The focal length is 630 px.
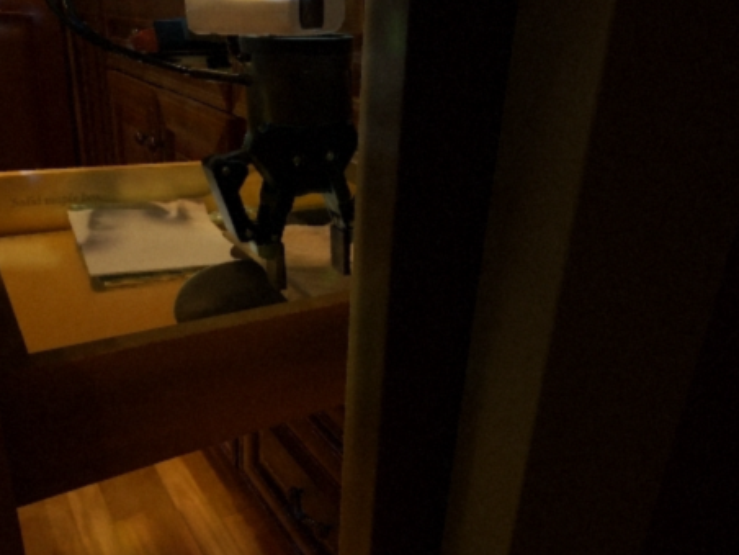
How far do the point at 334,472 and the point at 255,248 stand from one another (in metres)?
0.394

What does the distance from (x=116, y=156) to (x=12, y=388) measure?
119.5 cm

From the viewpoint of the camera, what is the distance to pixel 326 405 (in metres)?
0.470

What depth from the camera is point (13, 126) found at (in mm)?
1592

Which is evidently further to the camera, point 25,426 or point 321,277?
point 321,277

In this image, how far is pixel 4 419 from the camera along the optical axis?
347mm

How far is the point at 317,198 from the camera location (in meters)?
0.902

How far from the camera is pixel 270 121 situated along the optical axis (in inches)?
16.37

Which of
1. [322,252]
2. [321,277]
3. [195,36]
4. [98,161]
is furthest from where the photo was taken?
[98,161]

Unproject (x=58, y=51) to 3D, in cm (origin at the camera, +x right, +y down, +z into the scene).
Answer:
(-75.8, -54.9, 159.1)

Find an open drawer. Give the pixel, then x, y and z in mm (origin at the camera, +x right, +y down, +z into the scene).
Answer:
(0, 336), at (-209, 33, 374)

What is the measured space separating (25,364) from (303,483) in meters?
0.556

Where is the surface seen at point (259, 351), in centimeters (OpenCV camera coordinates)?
(-7.3, 4.8, 42.0)

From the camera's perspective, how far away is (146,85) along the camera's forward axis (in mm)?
1172

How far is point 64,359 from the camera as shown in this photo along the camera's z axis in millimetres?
355

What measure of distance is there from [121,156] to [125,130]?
0.085 metres

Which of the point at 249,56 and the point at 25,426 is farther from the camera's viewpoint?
the point at 249,56

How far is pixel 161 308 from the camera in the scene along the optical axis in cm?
56.8
